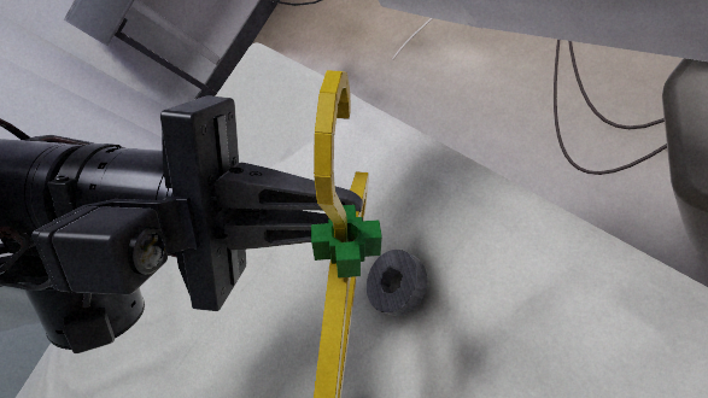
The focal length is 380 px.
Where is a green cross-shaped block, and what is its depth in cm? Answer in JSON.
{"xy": [372, 234], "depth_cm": 16.1}
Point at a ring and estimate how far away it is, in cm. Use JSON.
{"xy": [413, 296], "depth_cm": 27.4}
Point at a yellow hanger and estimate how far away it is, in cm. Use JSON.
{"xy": [337, 316], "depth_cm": 16.1}
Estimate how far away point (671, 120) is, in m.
0.356
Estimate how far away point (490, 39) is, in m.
0.946
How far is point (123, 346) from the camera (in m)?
0.652
